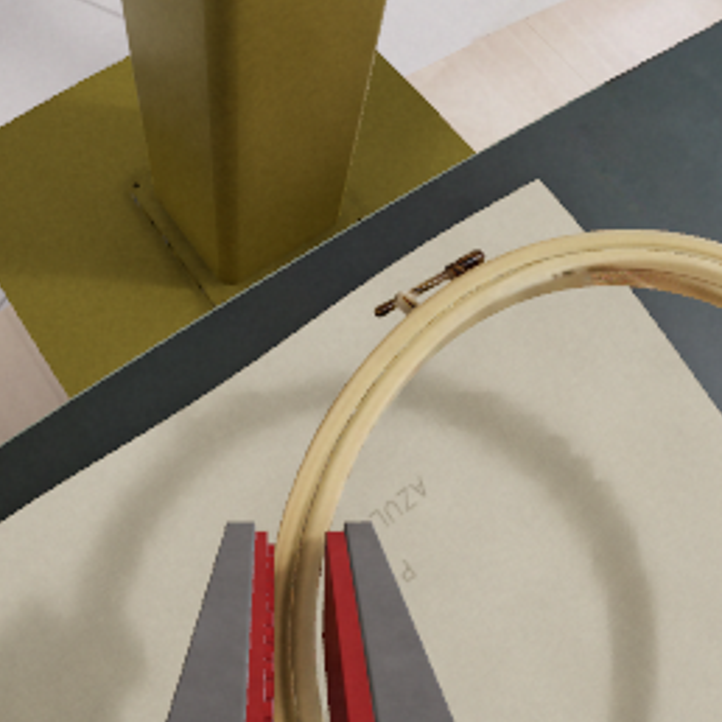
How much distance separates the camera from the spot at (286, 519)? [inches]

5.1

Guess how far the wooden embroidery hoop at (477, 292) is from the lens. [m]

0.148

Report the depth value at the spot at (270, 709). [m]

0.085

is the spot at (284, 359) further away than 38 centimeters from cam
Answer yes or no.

no

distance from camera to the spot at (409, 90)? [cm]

86.6

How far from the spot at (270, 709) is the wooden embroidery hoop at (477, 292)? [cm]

8.9

